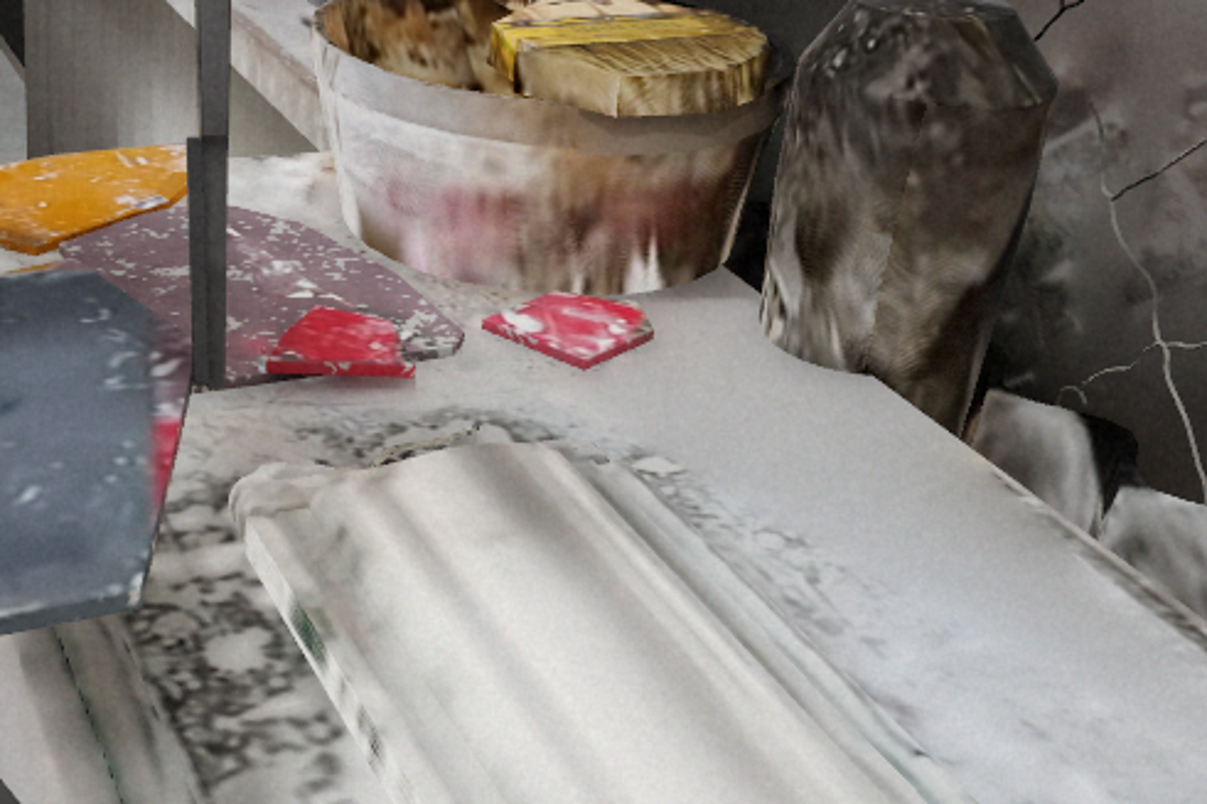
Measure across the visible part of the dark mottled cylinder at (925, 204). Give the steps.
Physical size: about 8.9 cm
Edges: (776, 170), (1024, 228)
Size in the image = sqrt((1024 - 776)^2 + (228 - 170)^2) = 255 px
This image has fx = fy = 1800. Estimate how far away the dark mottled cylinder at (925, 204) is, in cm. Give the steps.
Depth = focal length * physical size / size in the image = 1800 * 8.9 / 255 = 62.8 cm
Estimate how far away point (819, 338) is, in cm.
64.9
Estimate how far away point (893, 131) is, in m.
0.60
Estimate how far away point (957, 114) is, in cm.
58.9
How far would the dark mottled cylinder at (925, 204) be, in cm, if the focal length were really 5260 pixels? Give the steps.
Depth = focal length * physical size / size in the image = 5260 * 8.9 / 255 = 183.6 cm
